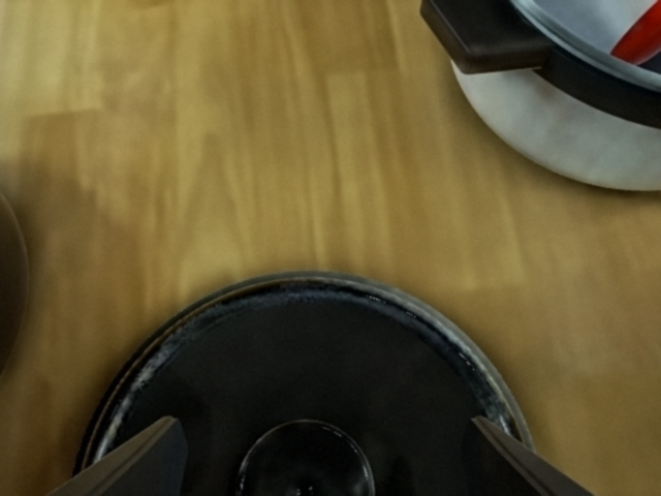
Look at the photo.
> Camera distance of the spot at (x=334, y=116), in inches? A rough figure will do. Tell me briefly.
Along the camera's viewing axis, the spot at (x=334, y=116) is 8 in out.
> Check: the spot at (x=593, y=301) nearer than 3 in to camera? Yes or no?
No
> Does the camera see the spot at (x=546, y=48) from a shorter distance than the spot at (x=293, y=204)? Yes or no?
Yes
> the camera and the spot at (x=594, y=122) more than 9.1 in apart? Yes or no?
No
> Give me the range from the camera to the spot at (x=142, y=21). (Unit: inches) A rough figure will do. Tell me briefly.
The depth of the spot at (x=142, y=21) is 9 in.
